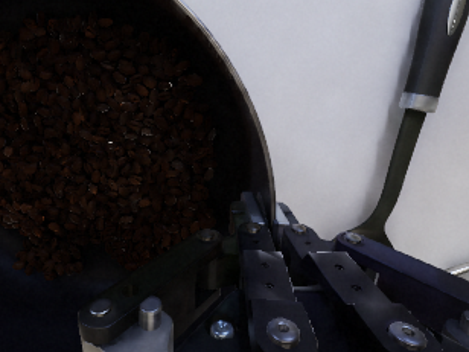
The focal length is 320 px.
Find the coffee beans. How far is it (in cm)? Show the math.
Position in the image: (51, 262)
Endpoints: (23, 242), (80, 273)
Size in the image = sqrt((80 - 23)^2 + (273 - 242)^2) = 65 px
True size ≈ 5.3 cm
Distance from the camera = focal length * true size / size in the image = 320 * 5.3 / 65 = 26.1 cm
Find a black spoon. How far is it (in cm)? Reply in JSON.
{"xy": [453, 9], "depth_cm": 22.0}
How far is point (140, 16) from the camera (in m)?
0.202
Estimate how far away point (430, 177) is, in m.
0.277
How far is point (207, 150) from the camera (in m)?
0.227
